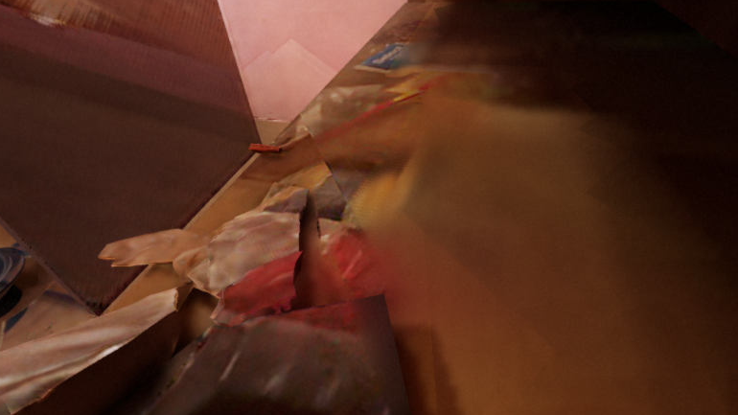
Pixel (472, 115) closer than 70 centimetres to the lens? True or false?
True
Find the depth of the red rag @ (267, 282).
Approximately 16.5 centimetres
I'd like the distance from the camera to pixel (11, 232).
Approximately 54.4 centimetres
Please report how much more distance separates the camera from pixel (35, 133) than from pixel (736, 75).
Approximately 19.1 centimetres
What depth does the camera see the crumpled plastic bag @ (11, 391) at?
Approximately 11.0 centimetres
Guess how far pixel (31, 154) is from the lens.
Approximately 54.0 centimetres
